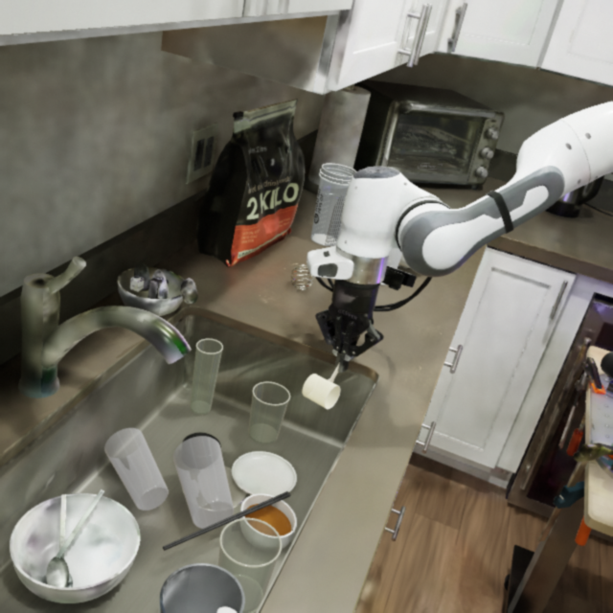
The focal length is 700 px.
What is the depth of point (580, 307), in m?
2.074
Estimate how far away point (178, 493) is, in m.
1.163
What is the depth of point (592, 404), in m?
1.503
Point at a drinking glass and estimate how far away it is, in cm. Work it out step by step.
Position in the image: (261, 417)
Opposite edges: (265, 444), (272, 382)
Apparent size = √((272 − 265)² + (444 − 382)²) = 62 px
Actual size ≈ 11.7 cm
Distance from the camera = focal length × actual size / apparent size = 700 × 11.7 / 62 = 132.1 cm
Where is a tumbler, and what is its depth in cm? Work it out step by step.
Position in the image: (211, 360)
Opposite edges: (202, 414), (210, 339)
Apparent size = √((210 − 202)² + (414 − 339)²) = 75 px
Actual size ≈ 15.0 cm
Distance from the camera = focal length × actual size / apparent size = 700 × 15.0 / 75 = 140.0 cm
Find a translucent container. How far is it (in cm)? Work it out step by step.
Position in the image: (129, 456)
Opposite edges: (118, 431), (156, 507)
Apparent size = √((156 − 118)² + (507 − 431)²) = 85 px
Actual size ≈ 14.7 cm
Distance from the camera = focal length × actual size / apparent size = 700 × 14.7 / 85 = 121.1 cm
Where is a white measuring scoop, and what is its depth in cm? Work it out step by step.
Position in the image: (315, 386)
Opposite edges: (302, 387), (339, 386)
Apparent size = √((339 − 302)² + (387 − 386)²) = 37 px
Actual size ≈ 6.4 cm
Distance from the camera = focal length × actual size / apparent size = 700 × 6.4 / 37 = 121.1 cm
